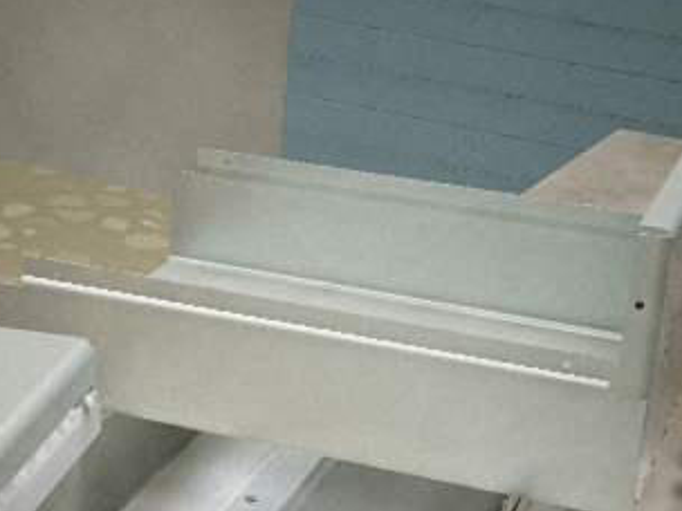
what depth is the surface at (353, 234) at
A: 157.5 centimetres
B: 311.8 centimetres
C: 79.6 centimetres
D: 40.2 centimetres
C
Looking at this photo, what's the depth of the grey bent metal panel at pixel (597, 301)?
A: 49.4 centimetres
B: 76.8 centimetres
B
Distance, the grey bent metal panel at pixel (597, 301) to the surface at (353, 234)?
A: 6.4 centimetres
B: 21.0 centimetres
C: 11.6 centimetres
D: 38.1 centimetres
C
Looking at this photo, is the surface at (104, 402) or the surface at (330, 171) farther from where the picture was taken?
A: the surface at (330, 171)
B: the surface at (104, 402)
A
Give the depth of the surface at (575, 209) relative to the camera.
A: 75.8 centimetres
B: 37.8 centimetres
A
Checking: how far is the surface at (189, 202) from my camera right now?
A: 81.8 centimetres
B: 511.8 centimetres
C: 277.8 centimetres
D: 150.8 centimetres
A
